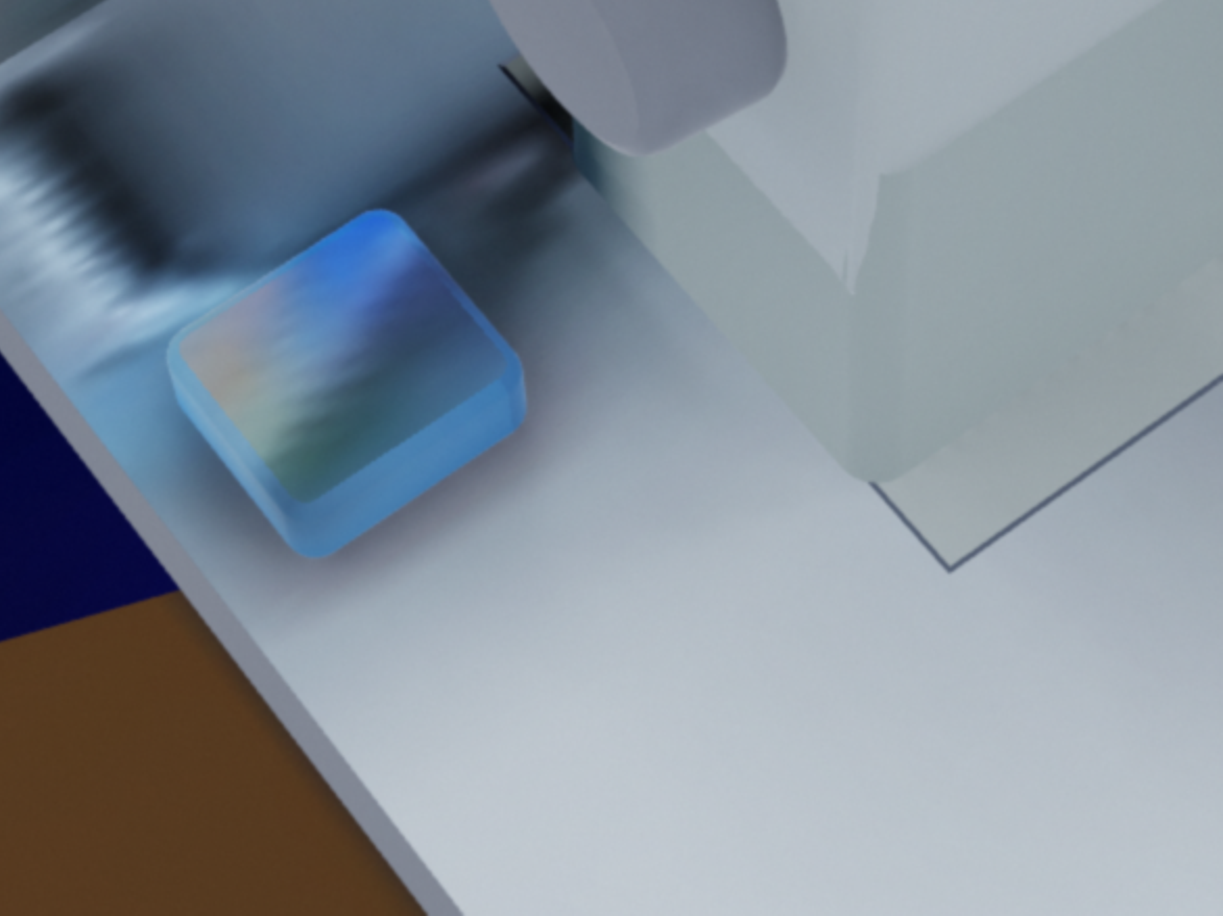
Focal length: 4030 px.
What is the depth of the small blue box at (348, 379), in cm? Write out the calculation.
Real size ≈ 7.0 cm
Endpoints: (225, 463), (469, 298)
Apparent size = √((469 - 225)² + (463 - 298)²) = 295 px
Depth = focal length · real size / apparent size = 4030 · 7.0 / 295 = 95.6 cm
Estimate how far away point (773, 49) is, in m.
0.819
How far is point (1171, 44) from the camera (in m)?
0.874
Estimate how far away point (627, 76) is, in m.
0.812
